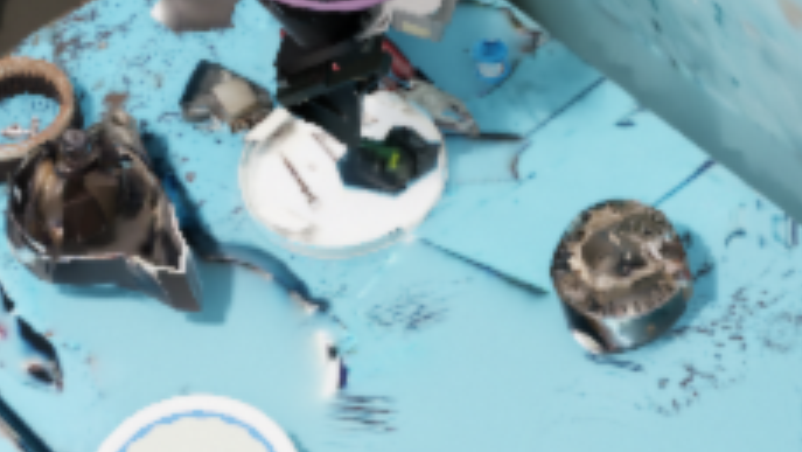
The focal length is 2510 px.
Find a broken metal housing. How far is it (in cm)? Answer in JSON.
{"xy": [64, 208], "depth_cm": 192.2}
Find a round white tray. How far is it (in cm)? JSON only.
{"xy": [383, 226], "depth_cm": 200.1}
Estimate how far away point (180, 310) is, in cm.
191.9
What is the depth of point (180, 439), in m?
1.85
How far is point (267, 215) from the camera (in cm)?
198.4
